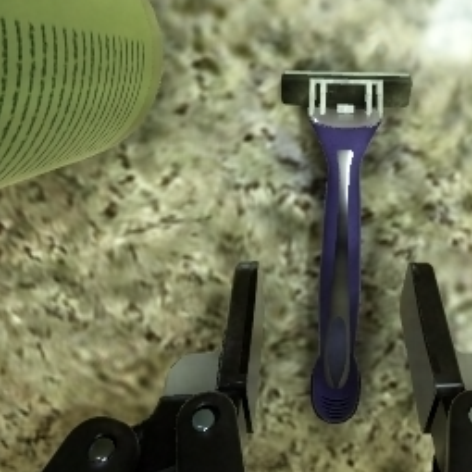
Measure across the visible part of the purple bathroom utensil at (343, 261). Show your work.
Actual span: about 12.0 cm
Endpoints: (340, 423), (347, 72)
Span in the image = sqrt((347 - 340)^2 + (423 - 72)^2) = 351 px
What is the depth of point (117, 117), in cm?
12.8
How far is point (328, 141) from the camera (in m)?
0.142
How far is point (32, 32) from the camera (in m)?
0.082
